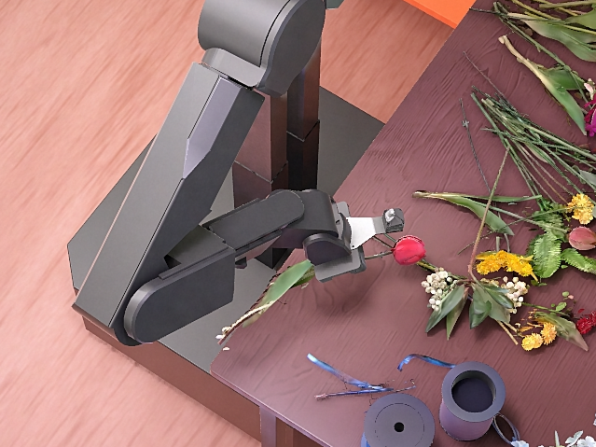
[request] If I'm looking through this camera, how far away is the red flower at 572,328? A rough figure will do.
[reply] It's about 229 cm away.
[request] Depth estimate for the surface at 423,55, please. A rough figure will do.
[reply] It's 340 cm away.
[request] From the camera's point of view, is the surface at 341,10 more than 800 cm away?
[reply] no
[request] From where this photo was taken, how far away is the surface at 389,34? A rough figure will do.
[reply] Around 342 cm.
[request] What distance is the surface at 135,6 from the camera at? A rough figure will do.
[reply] 344 cm, roughly.
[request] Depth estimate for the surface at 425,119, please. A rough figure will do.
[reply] The surface at 425,119 sits about 245 cm away.
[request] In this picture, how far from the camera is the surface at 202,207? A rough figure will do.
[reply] I'd estimate 190 cm.
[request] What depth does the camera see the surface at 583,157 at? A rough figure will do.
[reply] About 241 cm from the camera.
